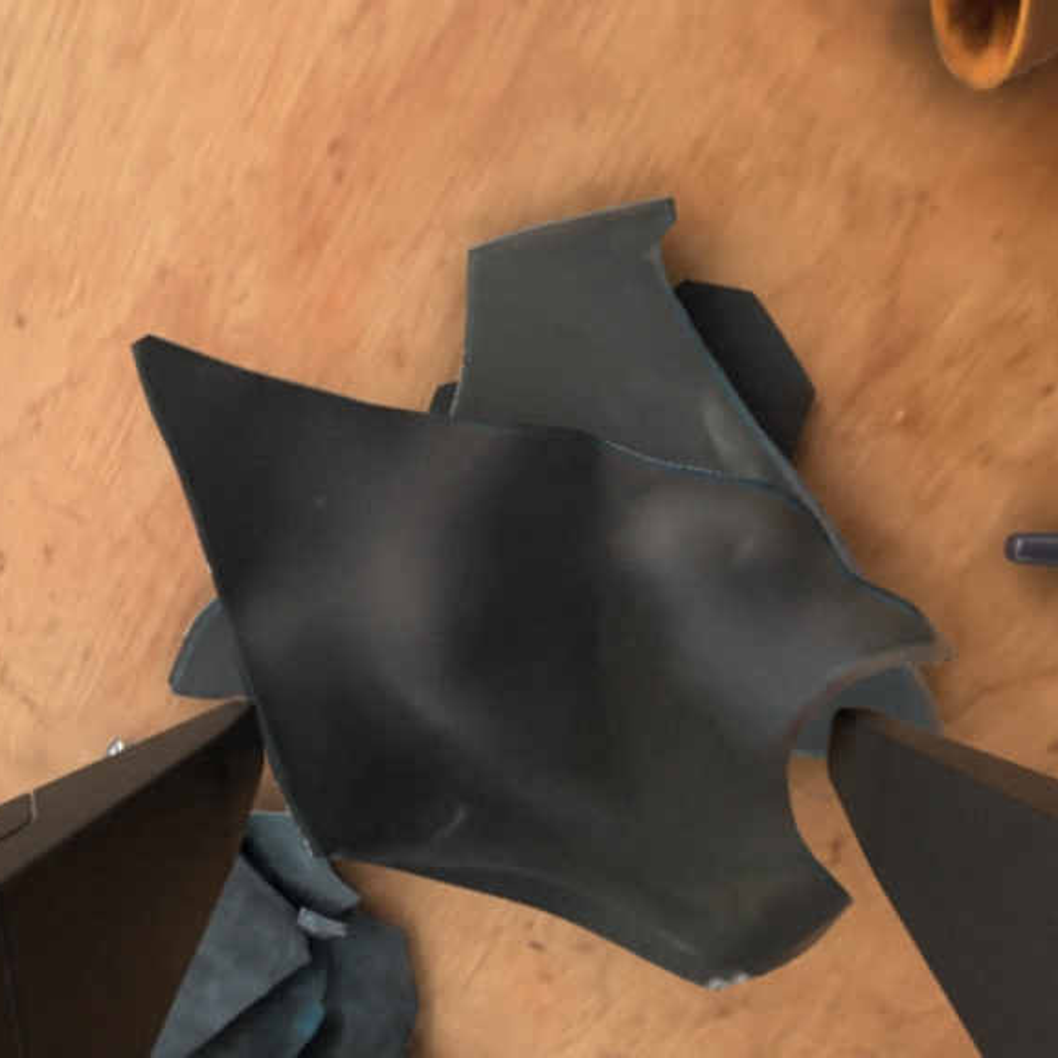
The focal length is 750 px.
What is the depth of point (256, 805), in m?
0.17
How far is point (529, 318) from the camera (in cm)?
13.0
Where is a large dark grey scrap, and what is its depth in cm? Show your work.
Pixel: (629, 737)
Edge pixels: (419, 876), (569, 428)
Span in pixels = √((569 − 419)² + (876 − 428)²) = 472 px
True span ≈ 7.0 cm
Depth = focal length × true span ÷ span in pixels = 750 × 7.0 ÷ 472 = 11.1 cm
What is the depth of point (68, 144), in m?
0.14
